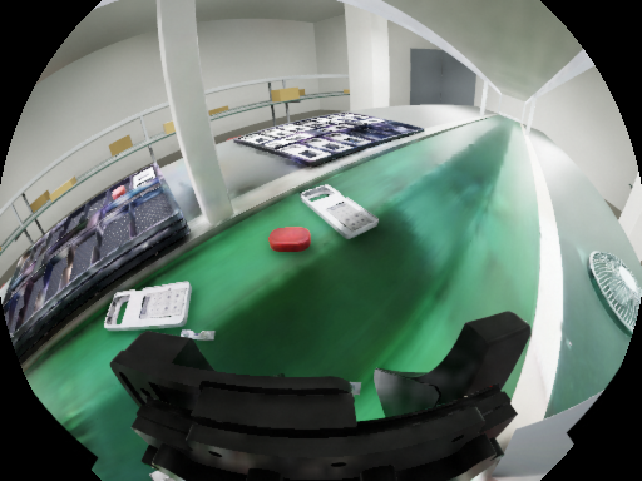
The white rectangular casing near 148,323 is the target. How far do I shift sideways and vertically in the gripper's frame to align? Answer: Left 200 millimetres, down 11 millimetres.
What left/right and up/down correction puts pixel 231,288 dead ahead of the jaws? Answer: Left 109 millimetres, up 12 millimetres.
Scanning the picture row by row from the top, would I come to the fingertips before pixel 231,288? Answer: No.
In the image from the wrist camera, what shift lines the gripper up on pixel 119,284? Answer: Left 292 millimetres, up 9 millimetres.
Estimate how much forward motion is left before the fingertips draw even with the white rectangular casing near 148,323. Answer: Approx. 52 millimetres.
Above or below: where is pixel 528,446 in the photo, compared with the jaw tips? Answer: Below.
